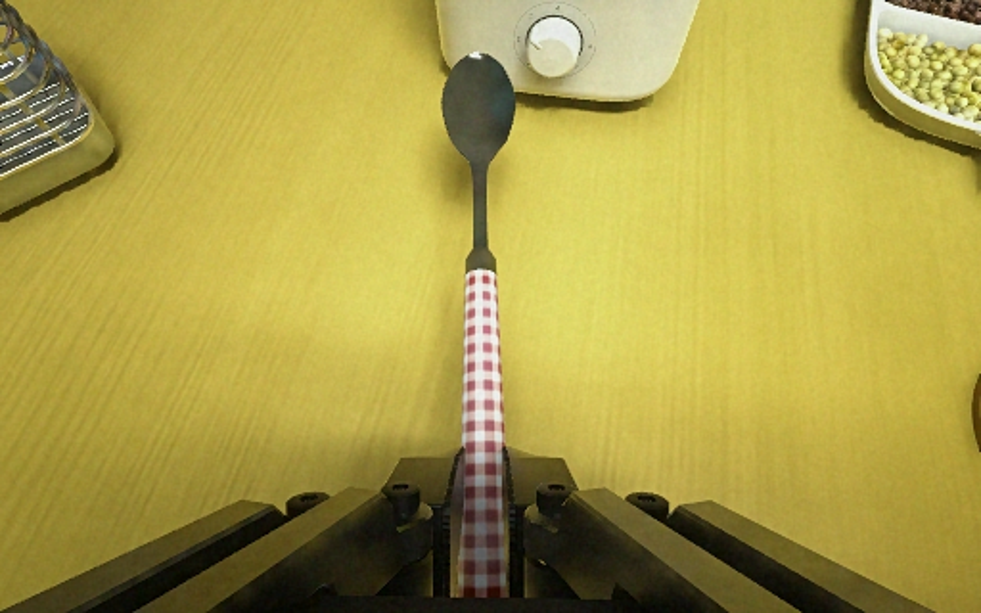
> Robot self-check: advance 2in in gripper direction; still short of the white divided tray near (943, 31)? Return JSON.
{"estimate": true}
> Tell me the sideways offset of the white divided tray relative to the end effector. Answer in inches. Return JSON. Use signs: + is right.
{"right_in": 10.1}
